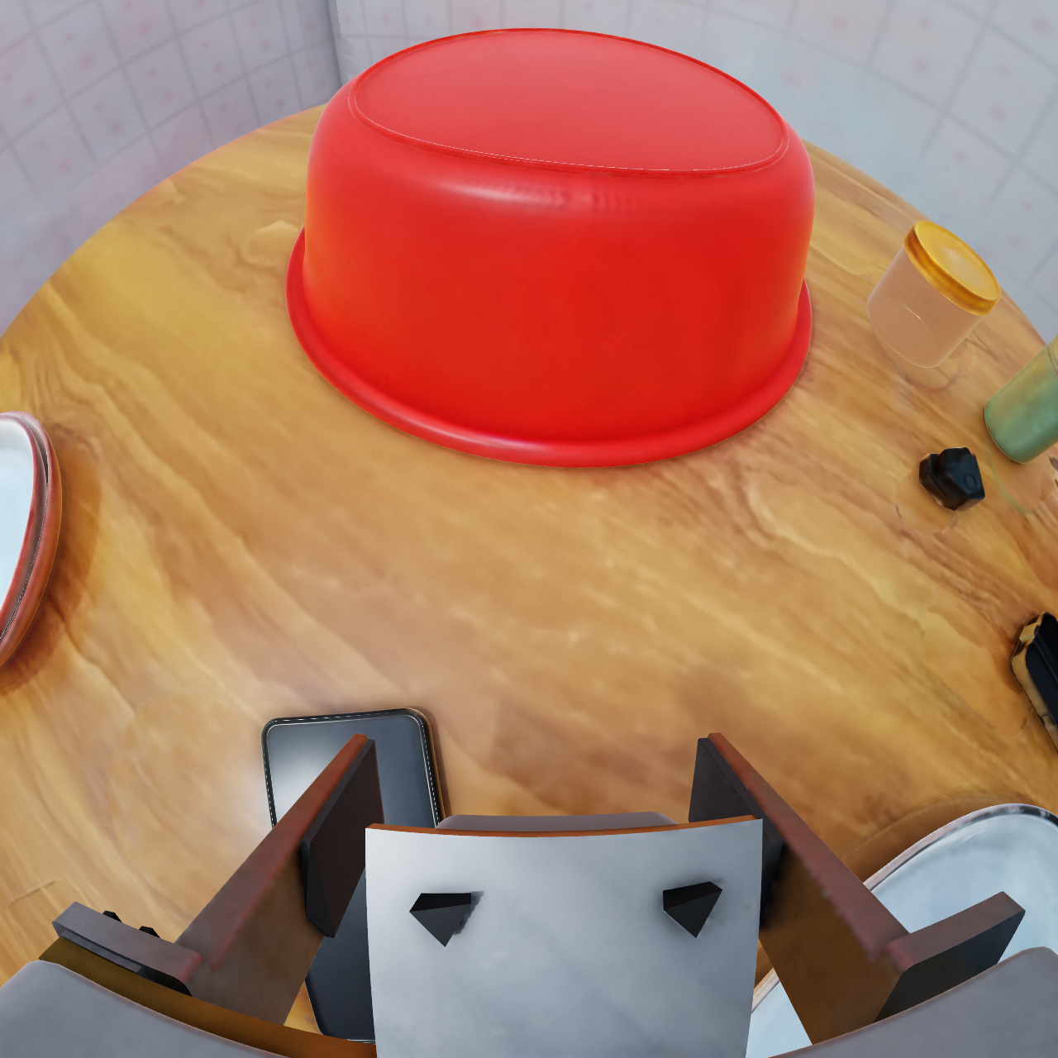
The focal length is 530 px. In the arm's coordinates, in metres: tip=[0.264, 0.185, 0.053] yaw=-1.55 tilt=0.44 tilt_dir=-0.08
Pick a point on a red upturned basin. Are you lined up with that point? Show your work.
Red upturned basin: at (530, 331)
Spot straight below the gripper: (525, 767)
Gap right in the image ≈ 0.000 m
Gap up in the image ≈ 0.184 m
Image right, in the arm's axes = (cos(yaw), sin(yaw)) = (cos(-1.55), sin(-1.55)) = (0.021, -1.000)
Image up, in the arm's axes = (-sin(yaw), cos(yaw)) = (1.000, 0.021)
Move = gap right × image right + gap up × image up = 0.000 × (0.021, -1.000) + 0.184 × (1.000, 0.021) = (0.184, 0.004) m
Goal = tip + move = (0.264, 0.185) + (0.184, 0.004) = (0.448, 0.189) m
Distance to move = √(0.184² + 0.004²) = 0.184 m
Lined up (within 0.02 m)? 0.184 ≥ 0.02, so no
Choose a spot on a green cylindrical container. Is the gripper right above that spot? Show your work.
Green cylindrical container: at (1032, 387)
Spot straight below the gripper: (525, 767)
Gap right in the image ≈ 0.373 m
Gap up in the image ≈ 0.208 m
Image right, in the arm's axes = (cos(yaw), sin(yaw)) = (cos(-1.55), sin(-1.55)) = (0.021, -1.000)
Image up, in the arm's axes = (-sin(yaw), cos(yaw)) = (1.000, 0.021)
Move = gap right × image right + gap up × image up = 0.373 × (0.021, -1.000) + 0.208 × (1.000, 0.021) = (0.216, -0.369) m
Goal = tip + move = (0.264, 0.185) + (0.216, -0.369) = (0.480, -0.184) m
Distance to move = √(0.216² + (-0.369)²) = 0.428 m
Lined up (within 0.02 m)? 0.428 ≥ 0.02, so no
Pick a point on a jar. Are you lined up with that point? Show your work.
Jar: at (910, 326)
Spot straight below the gripper: (525, 767)
Gap right in the image ≈ 0.287 m
Gap up in the image ≈ 0.269 m
Image right, in the arm's axes = (cos(yaw), sin(yaw)) = (cos(-1.55), sin(-1.55)) = (0.021, -1.000)
Image up, in the arm's axes = (-sin(yaw), cos(yaw)) = (1.000, 0.021)
Move = gap right × image right + gap up × image up = 0.287 × (0.021, -1.000) + 0.269 × (1.000, 0.021) = (0.275, -0.281) m
Goal = tip + move = (0.264, 0.185) + (0.275, -0.281) = (0.539, -0.096) m
Distance to move = √(0.275² + (-0.281)²) = 0.393 m
Lined up (within 0.02 m)? 0.393 ≥ 0.02, so no
